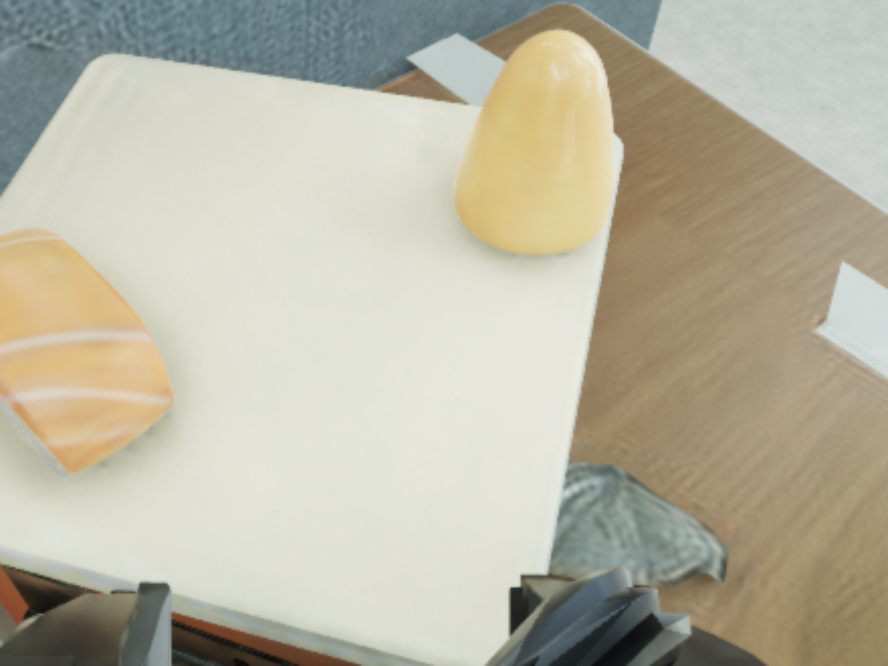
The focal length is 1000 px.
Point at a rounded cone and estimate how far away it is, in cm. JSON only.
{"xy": [533, 112], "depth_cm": 20.3}
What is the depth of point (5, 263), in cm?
19.6
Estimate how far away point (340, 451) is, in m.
0.20
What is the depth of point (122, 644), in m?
0.11
